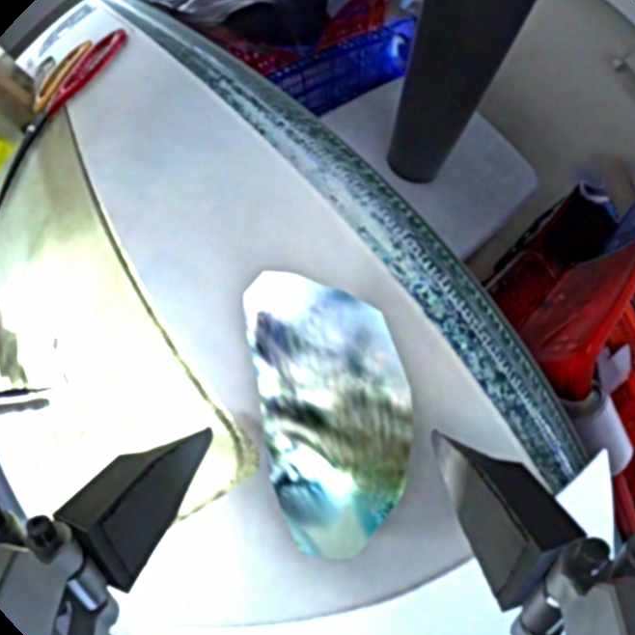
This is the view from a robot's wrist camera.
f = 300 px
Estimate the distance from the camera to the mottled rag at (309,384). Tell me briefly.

Estimated at 80 mm.

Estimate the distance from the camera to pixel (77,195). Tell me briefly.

Estimated at 133 mm.

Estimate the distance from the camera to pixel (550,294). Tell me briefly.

Estimated at 539 mm.

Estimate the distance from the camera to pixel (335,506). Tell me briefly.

Estimated at 86 mm.

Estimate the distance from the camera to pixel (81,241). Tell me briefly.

Estimated at 129 mm.

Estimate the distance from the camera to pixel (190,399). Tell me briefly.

Estimated at 117 mm.

